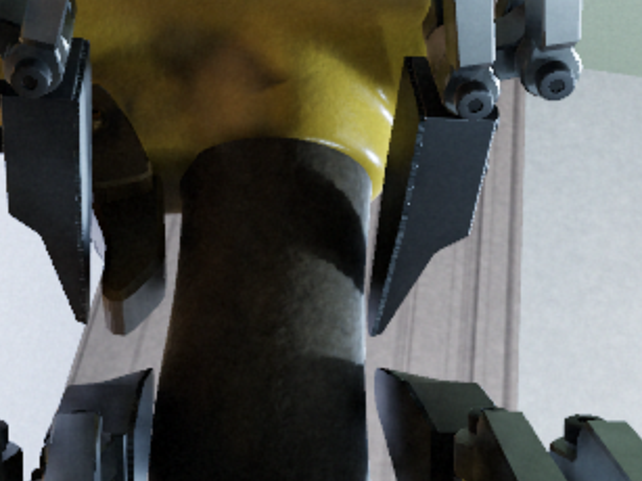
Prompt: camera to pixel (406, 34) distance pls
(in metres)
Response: 0.243 m

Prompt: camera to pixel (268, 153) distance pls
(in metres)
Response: 0.230 m

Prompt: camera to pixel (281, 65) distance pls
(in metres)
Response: 0.239 m

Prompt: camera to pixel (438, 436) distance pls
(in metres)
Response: 0.176 m

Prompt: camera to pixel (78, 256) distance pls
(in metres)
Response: 0.214 m

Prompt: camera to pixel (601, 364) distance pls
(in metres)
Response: 2.039 m

